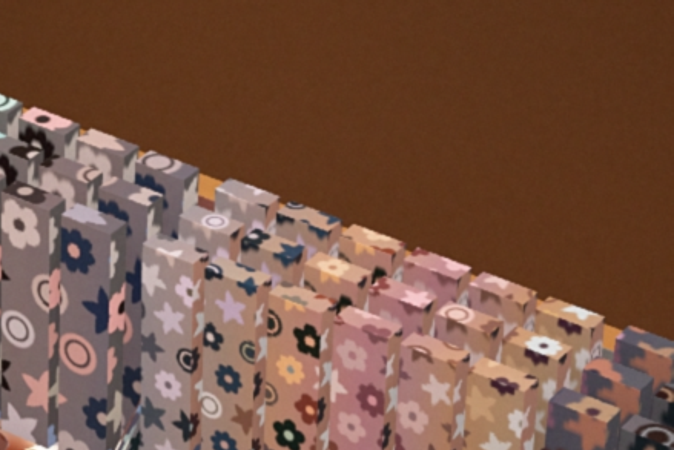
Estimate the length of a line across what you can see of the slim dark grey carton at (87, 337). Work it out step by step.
Actual span ≈ 3.1 cm
Endpoints: (60, 337), (122, 338)
Apparent span = √((122 - 60)² + (338 - 337)²) = 62 px
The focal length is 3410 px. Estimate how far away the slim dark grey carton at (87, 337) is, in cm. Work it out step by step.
Depth = focal length × actual span / apparent span = 3410 × 3.1 / 62 = 170.5 cm
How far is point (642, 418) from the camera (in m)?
1.466
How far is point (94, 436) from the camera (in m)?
1.651
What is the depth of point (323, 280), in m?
1.564
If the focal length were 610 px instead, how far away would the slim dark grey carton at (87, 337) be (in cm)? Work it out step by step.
Depth = focal length × actual span / apparent span = 610 × 3.1 / 62 = 30.5 cm
